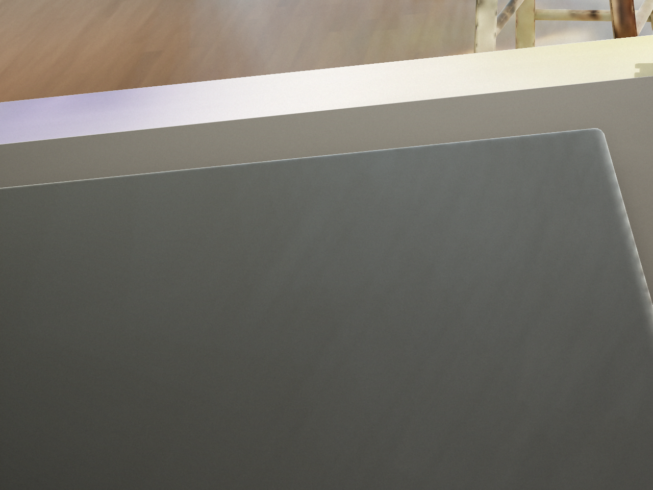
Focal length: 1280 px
Prompt: Need depth of point (570, 59) from the camera. [metres] Reply in plain English.
Response: The camera depth at point (570, 59) is 0.861 m.

Prompt: What distance separates point (387, 119) from the camera, in metres? Reply in plain English.
Response: In camera coordinates, point (387, 119) has a depth of 0.599 m.

Prompt: Compare the depth of point (573, 489) and point (382, 197). Which is farther? Reply in plain English.
Response: Comparing how far point (573, 489) and point (382, 197) are from the camera, the farther is point (382, 197).

Prompt: Measure the straight-line distance from point (573, 489) to point (100, 430). [metres] Reply in plain English.
Response: The estimated distance from point (100, 430) to point (573, 489) is 0.143 m.

Prompt: Please estimate how far point (387, 119) lies from point (372, 294). [metres] Reply in plain English.
Response: The straight-line distance between point (387, 119) and point (372, 294) is 0.185 m.

